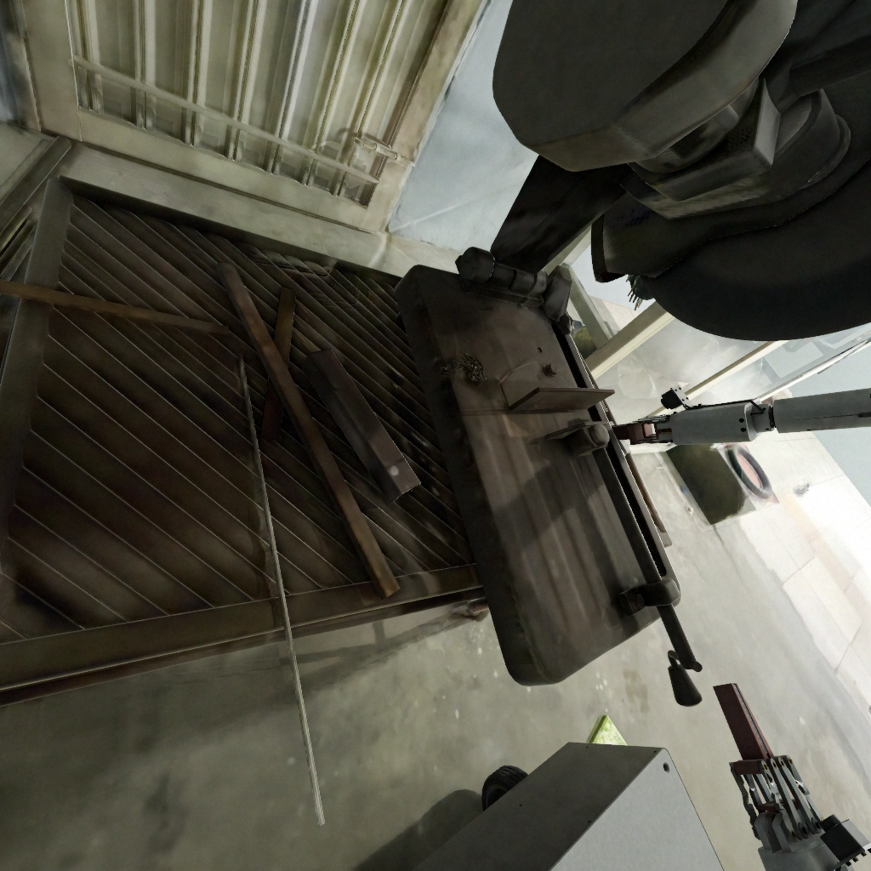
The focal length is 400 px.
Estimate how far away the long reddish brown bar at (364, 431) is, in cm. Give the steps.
Actual span ≈ 17.3 cm
Edge pixels: (311, 352), (406, 494)
Apparent span = sqrt((406 - 311)^2 + (494 - 352)^2) = 171 px
Distance = focal length * actual span / apparent span = 400 * 17.3 / 171 = 40.5 cm
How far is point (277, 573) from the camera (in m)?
0.309
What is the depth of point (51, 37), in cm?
93.1
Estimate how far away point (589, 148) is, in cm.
27.3
